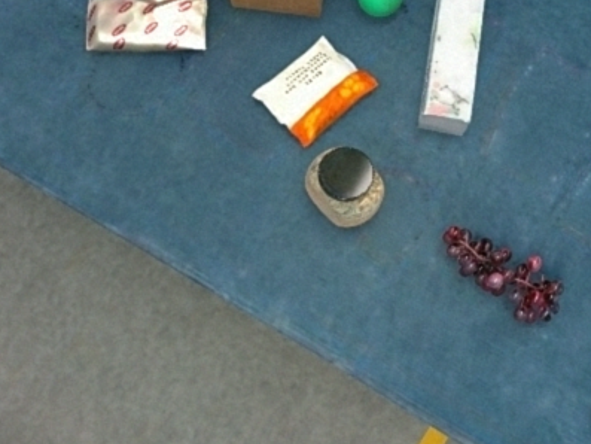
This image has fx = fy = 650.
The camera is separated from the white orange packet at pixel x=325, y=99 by 2.7 ft.
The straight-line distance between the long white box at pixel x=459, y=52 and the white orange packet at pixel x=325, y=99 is 0.6 ft.
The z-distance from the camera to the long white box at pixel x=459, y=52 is 2.7 ft.
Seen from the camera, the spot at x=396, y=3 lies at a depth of 2.8 ft.
